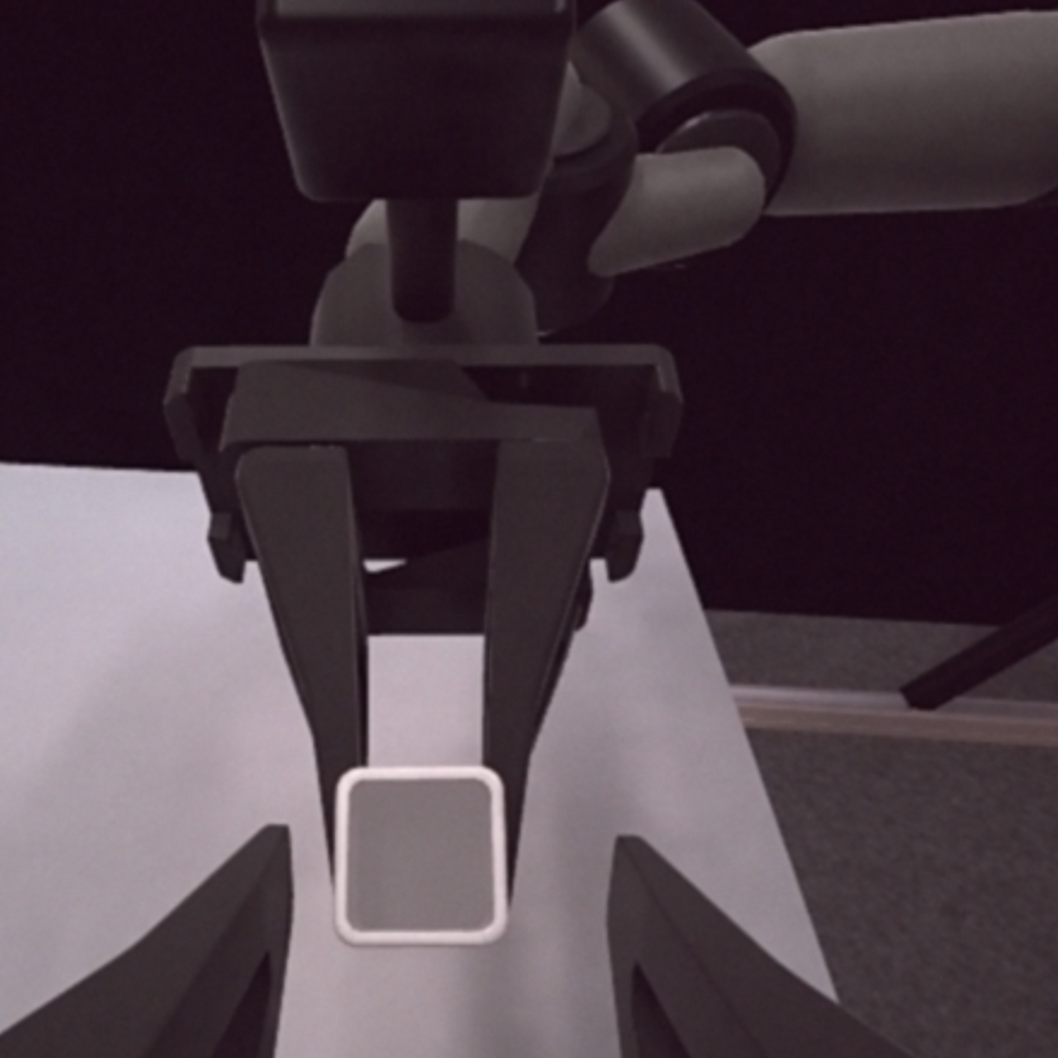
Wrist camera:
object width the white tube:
2 cm.
